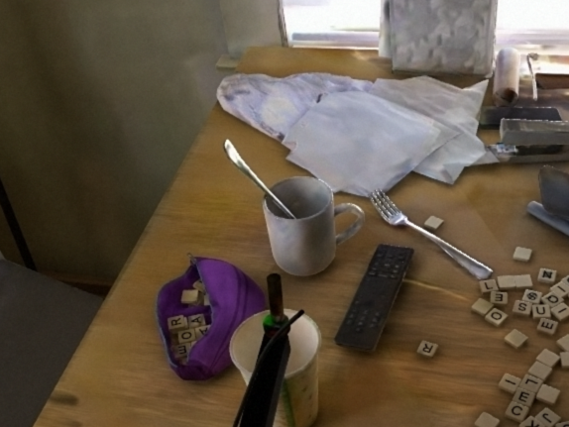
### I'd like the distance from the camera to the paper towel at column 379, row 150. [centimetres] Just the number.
117

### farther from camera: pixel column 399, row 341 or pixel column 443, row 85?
pixel column 443, row 85

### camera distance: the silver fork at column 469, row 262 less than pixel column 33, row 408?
Yes.

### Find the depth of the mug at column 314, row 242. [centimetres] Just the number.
99

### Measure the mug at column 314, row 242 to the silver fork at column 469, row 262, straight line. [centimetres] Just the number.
19

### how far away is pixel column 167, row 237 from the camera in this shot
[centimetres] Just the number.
113

